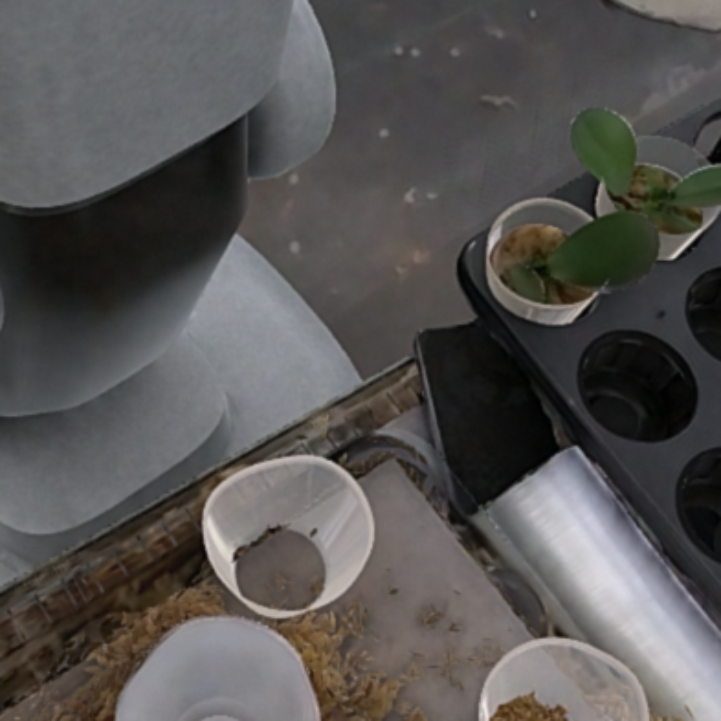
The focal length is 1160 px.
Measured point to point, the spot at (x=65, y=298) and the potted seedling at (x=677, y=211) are 15.3 in apart.
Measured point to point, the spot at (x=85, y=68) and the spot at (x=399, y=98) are 50.6 in apart.
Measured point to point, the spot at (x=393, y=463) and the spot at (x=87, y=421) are 18.0 in apart.
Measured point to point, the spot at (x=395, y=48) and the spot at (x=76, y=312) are 48.0 in apart.
